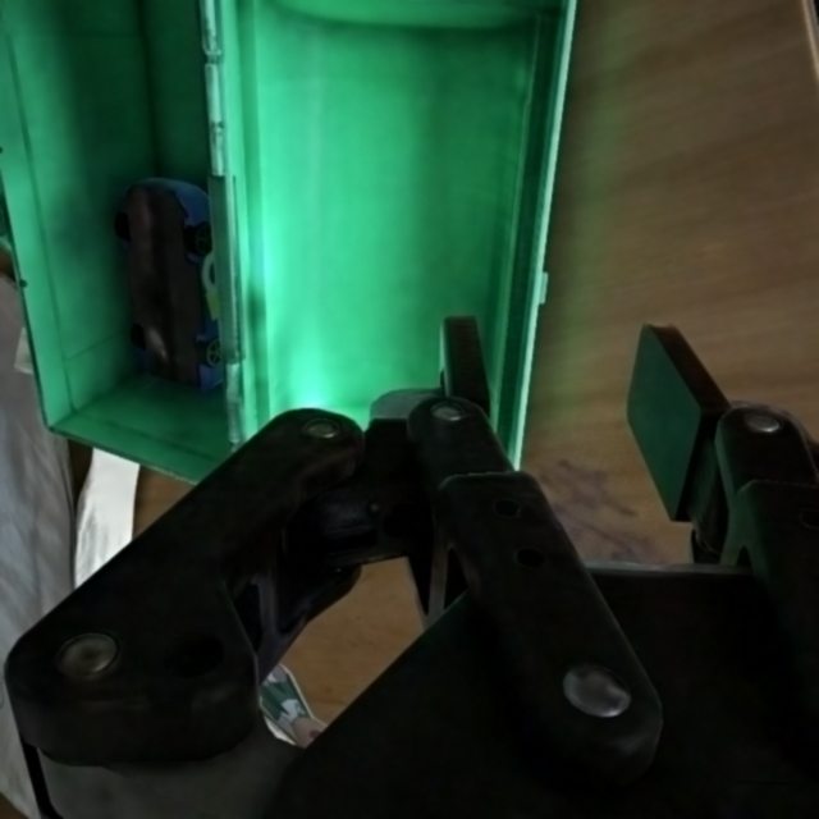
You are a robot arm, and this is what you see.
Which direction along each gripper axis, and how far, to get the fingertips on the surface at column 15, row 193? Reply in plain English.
Estimate: 14.0 cm to the left, 1.0 cm up and 8.5 cm forward.
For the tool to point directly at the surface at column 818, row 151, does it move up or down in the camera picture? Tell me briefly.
Move up in the image.
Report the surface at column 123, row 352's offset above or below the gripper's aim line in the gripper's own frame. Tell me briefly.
It's 5.1 cm down in the gripper's frame.
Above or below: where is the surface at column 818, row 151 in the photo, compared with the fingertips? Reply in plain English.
In the photo, the surface at column 818, row 151 is above the fingertips.
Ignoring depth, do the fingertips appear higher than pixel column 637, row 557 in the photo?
Yes.
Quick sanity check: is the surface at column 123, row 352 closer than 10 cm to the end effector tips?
No
